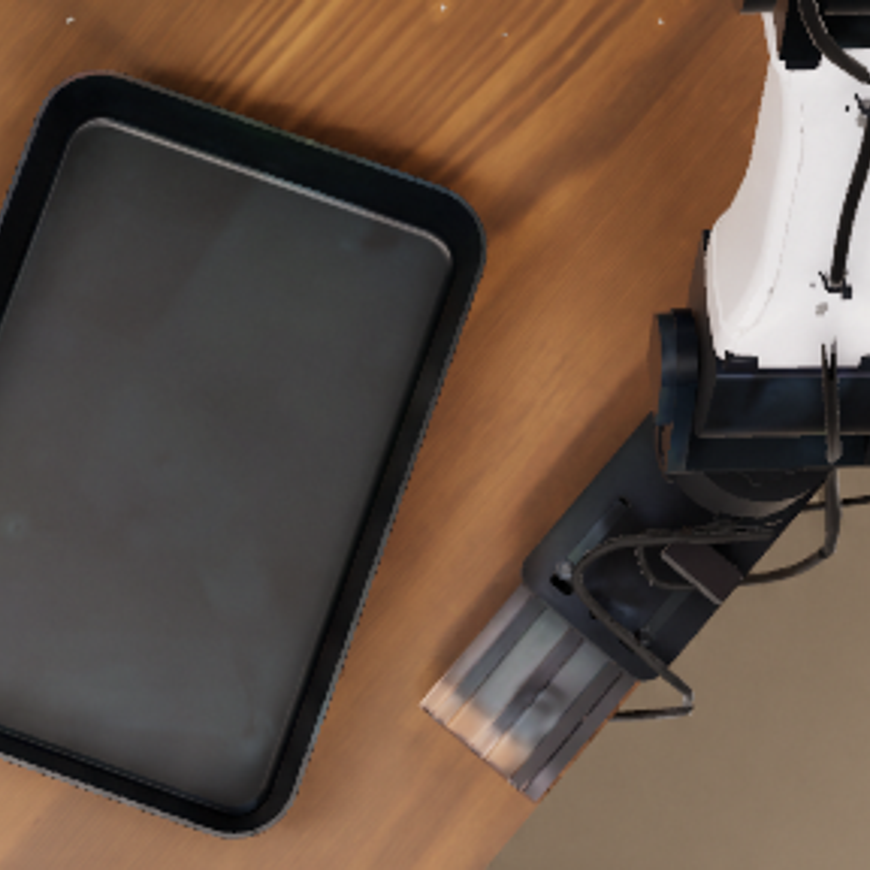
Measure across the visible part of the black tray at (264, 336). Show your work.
Real span ≈ 27.3 cm
Opposite edges: (47, 776), (282, 130)
Span in the image = √((282 - 47)² + (776 - 130)²) = 687 px
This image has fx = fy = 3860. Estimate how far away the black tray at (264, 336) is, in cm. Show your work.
Distance from the camera = focal length · real span / span in the image = 3860 · 27.3 / 687 = 153.4 cm
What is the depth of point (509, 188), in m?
1.566
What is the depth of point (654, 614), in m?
1.512
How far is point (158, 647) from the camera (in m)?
1.539
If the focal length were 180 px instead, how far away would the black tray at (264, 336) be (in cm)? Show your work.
Distance from the camera = focal length · real span / span in the image = 180 · 27.3 / 687 = 7.2 cm
